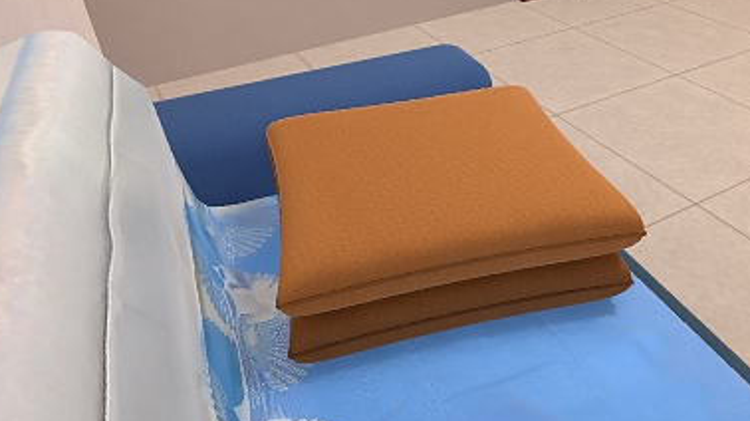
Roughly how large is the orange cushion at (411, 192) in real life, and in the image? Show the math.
Actual size ≈ 45.1 cm
Edge pixels: (280, 219), (585, 158)
Size in pixels = sqrt((585 - 280)^2 + (219 - 158)^2) = 311 px
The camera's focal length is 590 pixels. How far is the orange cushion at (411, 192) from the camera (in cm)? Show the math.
Depth = focal length * actual size / size in pixels = 590 * 45.1 / 311 = 85.6 cm
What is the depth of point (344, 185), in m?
0.84
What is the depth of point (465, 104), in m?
1.02
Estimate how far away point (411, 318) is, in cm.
81.6
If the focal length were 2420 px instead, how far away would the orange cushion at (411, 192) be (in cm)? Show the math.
Depth = focal length * actual size / size in pixels = 2420 * 45.1 / 311 = 350.9 cm
